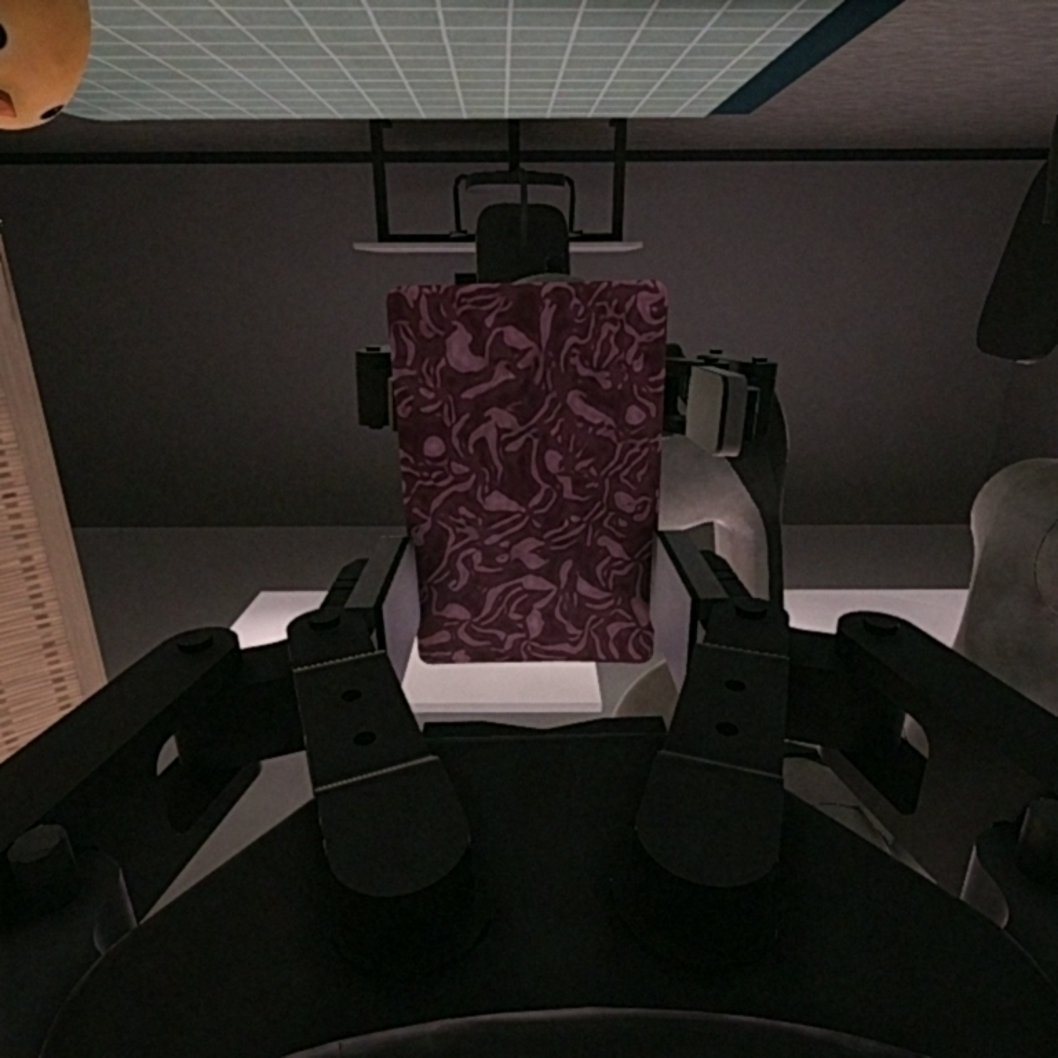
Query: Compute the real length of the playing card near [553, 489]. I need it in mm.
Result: 85 millimeters
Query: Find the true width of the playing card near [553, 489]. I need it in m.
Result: 0.06 meters
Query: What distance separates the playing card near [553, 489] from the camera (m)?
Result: 0.15 meters
